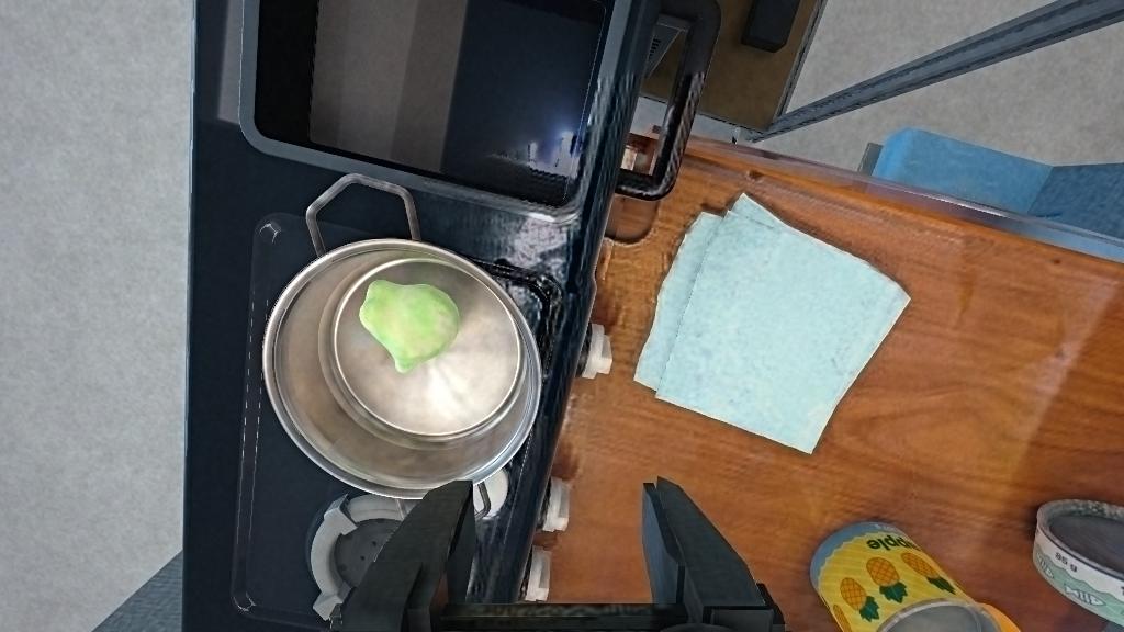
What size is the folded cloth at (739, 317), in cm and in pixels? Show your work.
Actual span ≈ 12.1 cm
Opposite edges: (666, 277), (853, 380)
Span in pixels = √((853 - 666)² + (380 - 277)²) = 213 px
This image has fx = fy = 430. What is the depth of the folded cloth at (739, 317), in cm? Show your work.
Distance = focal length × actual span / span in pixels = 430 × 12.1 / 213 = 24.4 cm
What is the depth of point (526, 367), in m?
0.183
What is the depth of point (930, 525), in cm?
26.7
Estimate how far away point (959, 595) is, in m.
0.217
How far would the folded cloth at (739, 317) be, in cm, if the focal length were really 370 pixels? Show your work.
Distance = focal length × actual span / span in pixels = 370 × 12.1 / 213 = 21.0 cm
